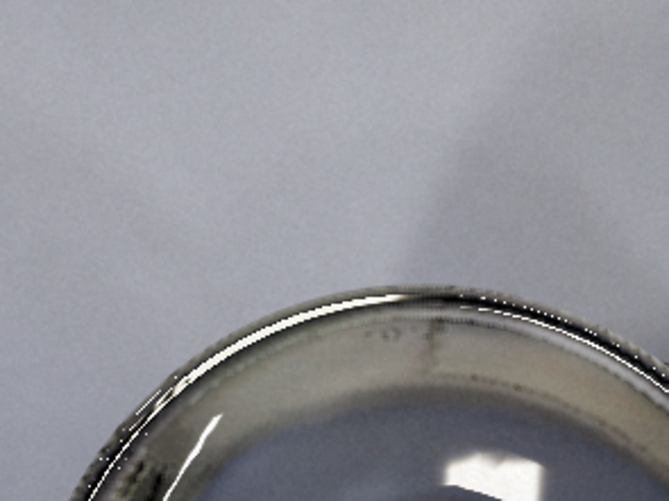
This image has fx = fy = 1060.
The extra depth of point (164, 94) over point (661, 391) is 17.6 cm.
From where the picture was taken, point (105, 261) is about 28.8 cm away.
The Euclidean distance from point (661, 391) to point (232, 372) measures 5.2 cm.
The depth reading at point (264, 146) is 29.9 cm.
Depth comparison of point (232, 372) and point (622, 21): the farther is point (622, 21).
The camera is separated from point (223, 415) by 12.4 cm.
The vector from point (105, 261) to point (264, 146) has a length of 5.5 cm.
